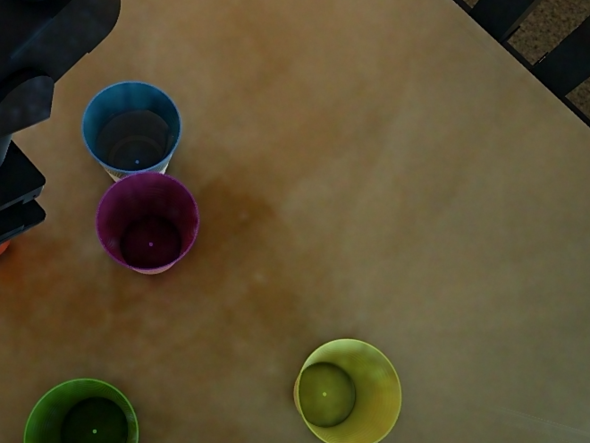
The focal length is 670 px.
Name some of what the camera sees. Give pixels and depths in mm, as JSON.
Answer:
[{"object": "yellow plastic cup", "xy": [358, 378], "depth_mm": 557}, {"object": "purple plastic cup", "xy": [147, 203], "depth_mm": 554}, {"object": "blue plastic cup", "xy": [122, 119], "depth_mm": 548}]

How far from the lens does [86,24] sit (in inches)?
14.24

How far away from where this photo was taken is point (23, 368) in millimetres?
528

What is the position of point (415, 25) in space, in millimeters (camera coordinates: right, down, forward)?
(119, -195, 674)

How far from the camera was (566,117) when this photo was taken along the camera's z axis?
67.6 centimetres

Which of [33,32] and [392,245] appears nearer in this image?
[33,32]

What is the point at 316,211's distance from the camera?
0.606m

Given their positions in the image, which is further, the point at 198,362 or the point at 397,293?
the point at 397,293

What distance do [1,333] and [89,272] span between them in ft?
0.278

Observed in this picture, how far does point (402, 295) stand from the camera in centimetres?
60.0

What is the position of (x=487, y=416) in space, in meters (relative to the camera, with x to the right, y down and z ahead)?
(0.161, 0.164, 0.586)

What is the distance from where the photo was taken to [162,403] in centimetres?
54.1

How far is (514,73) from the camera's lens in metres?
0.679

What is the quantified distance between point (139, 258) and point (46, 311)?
87 millimetres

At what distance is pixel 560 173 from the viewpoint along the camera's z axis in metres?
0.659

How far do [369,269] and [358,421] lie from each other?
13.1 cm

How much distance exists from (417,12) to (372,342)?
0.332m

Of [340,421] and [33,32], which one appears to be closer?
[33,32]
